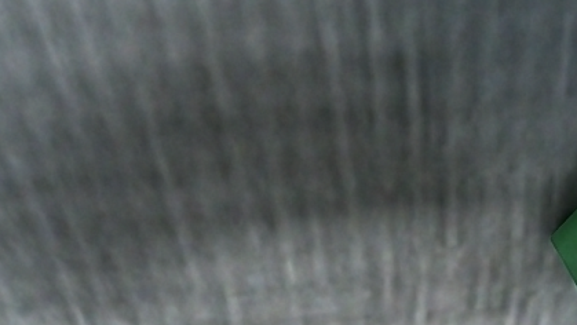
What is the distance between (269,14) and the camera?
0.456 ft

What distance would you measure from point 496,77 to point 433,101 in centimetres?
1.4

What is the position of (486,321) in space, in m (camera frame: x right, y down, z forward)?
(0.052, 0.042, 0.176)

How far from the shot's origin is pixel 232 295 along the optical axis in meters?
0.172

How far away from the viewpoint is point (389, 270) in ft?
0.553

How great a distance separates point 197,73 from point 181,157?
0.020 m

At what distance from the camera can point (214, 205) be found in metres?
0.159

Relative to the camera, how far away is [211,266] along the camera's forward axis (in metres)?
0.167

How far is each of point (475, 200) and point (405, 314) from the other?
0.121ft

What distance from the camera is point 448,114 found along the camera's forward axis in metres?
0.149

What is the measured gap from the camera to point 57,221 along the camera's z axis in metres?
0.161

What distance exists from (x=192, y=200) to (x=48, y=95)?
0.038 meters

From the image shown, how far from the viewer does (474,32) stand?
5.56 inches

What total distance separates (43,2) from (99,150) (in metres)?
0.033

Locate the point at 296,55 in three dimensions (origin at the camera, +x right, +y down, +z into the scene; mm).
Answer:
(2, -21, 143)

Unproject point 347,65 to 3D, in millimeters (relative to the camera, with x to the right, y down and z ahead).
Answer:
(12, -19, 144)

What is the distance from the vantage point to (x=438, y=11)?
13.9cm
